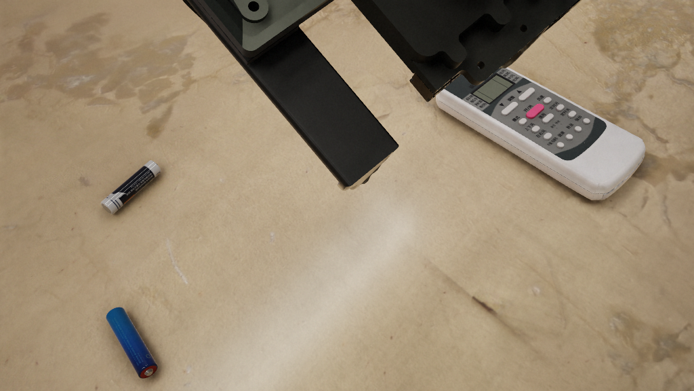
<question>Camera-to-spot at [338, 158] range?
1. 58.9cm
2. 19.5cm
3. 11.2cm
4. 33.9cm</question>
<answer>2</answer>
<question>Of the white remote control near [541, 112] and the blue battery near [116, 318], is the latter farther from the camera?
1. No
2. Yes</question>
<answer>1</answer>
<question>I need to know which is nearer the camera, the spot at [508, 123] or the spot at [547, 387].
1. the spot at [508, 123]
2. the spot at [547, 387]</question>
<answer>2</answer>
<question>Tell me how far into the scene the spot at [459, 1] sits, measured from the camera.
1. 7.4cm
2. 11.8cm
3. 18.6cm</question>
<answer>3</answer>
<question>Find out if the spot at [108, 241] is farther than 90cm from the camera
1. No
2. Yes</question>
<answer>1</answer>
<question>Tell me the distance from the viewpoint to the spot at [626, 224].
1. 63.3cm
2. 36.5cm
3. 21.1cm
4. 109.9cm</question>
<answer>2</answer>
